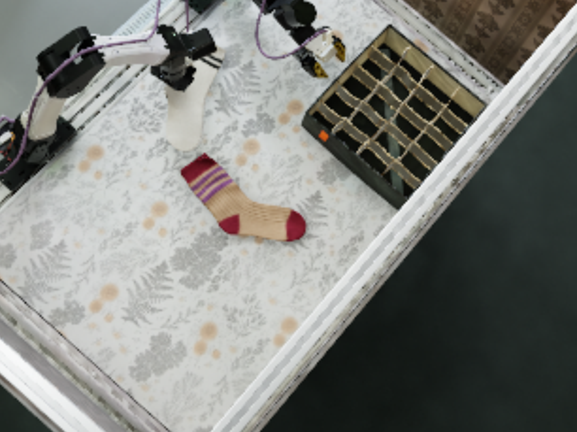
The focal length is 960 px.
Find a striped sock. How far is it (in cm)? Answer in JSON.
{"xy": [225, 200], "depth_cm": 224.7}
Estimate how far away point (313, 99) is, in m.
2.373
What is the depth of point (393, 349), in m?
2.988
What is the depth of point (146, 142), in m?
2.270
